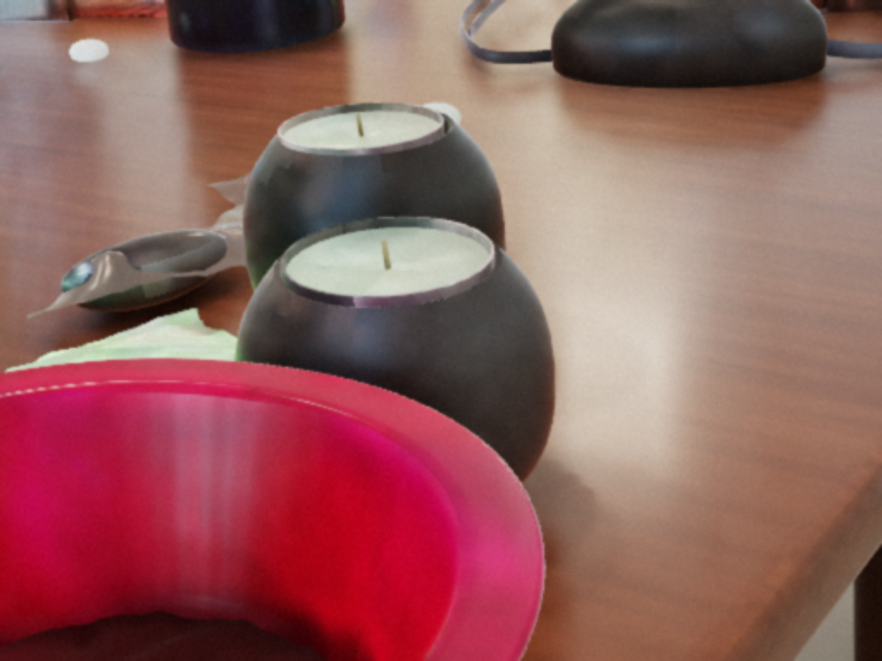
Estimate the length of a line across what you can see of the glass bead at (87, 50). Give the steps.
Physical span: about 1.8 cm
Edges: (68, 50), (108, 50)
Span in the image = 108 - 68 = 40 px
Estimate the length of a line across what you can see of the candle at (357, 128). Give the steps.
Physical span: about 4.1 cm
Edges: (277, 133), (444, 124)
Span in the image = sqrt((444 - 277)^2 + (133 - 124)^2) = 167 px
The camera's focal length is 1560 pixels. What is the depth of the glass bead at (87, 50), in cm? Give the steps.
Distance = focal length * physical span / span in the image = 1560 * 1.8 / 40 = 70.2 cm
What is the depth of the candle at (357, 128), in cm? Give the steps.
Distance = focal length * physical span / span in the image = 1560 * 4.1 / 167 = 38.3 cm
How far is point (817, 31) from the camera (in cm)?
59.7
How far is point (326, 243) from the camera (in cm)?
31.8
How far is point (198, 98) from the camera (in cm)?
64.3
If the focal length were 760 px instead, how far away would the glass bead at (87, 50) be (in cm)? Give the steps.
Distance = focal length * physical span / span in the image = 760 * 1.8 / 40 = 34.2 cm
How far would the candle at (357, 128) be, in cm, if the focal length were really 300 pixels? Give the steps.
Distance = focal length * physical span / span in the image = 300 * 4.1 / 167 = 7.4 cm
